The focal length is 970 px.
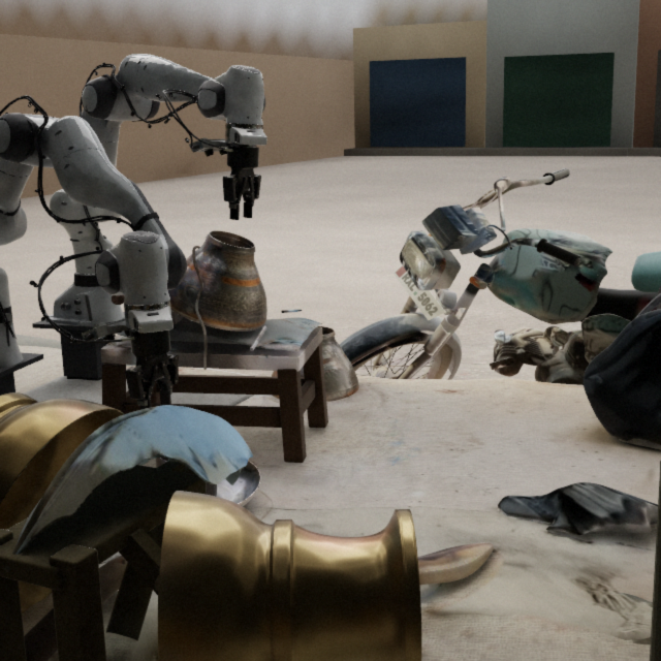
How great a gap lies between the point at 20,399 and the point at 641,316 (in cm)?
140.0

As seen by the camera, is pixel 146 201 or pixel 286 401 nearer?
pixel 146 201

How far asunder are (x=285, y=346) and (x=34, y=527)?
3.224ft

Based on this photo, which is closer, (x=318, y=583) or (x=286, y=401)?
(x=318, y=583)

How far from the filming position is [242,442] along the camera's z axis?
1490 millimetres

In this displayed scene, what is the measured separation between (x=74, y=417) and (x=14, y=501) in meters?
0.299

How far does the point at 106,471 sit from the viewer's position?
1.306 metres

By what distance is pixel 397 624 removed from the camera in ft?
3.532

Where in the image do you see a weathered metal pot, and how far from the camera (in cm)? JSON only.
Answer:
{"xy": [221, 251], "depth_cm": 219.0}

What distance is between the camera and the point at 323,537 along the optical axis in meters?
1.158

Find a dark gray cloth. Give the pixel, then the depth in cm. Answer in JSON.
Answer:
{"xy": [634, 512], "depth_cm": 174.6}

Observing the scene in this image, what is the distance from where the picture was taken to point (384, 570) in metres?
1.104

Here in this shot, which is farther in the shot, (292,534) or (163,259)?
(163,259)

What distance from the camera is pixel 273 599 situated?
1072mm

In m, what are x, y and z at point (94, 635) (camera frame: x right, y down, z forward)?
(-0.300, 0.388, 1.228)

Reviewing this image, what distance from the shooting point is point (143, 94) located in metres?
2.452

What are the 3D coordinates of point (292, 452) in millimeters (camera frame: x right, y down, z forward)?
(-86, 280, 2205)

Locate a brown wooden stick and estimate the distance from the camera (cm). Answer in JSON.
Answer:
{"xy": [476, 555], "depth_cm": 171.3}

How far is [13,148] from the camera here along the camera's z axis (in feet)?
6.516

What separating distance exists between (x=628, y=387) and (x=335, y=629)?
1.322 metres
